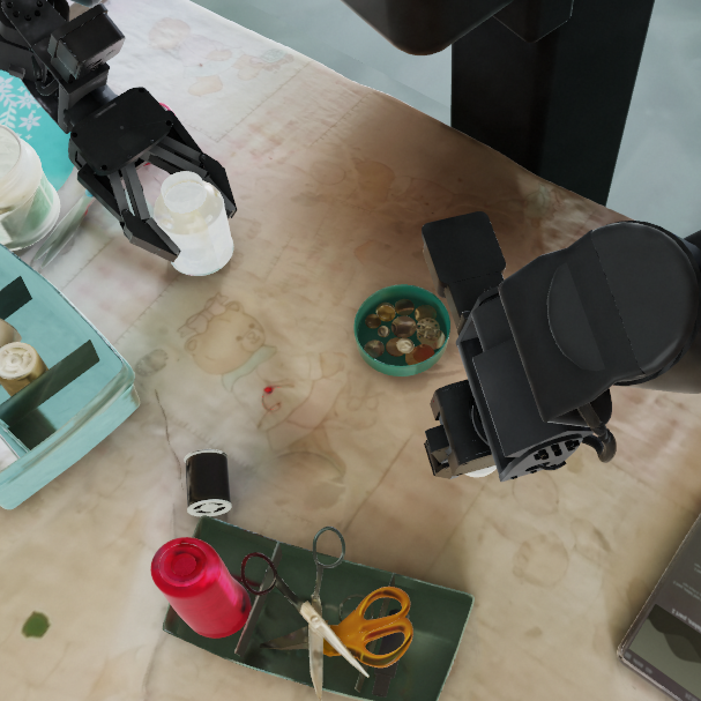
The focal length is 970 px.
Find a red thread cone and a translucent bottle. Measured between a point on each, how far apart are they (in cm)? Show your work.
Red thread cone: at (208, 603), depth ≈ 65.4 cm
Translucent bottle: at (189, 202), depth ≈ 81.0 cm
Gap across the image ≈ 30.3 cm
Depth gap = 81.0 − 65.4 = 15.6 cm
Total distance = √(gap across the image² + depth gap²) = √(30.3² + 15.6²) = 34.1 cm
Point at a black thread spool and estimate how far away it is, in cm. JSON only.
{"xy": [199, 484], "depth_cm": 75.7}
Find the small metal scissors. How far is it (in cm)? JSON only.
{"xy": [317, 640], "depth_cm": 70.7}
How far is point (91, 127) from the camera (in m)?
0.805
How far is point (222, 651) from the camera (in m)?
0.727
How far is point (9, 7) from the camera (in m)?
0.769
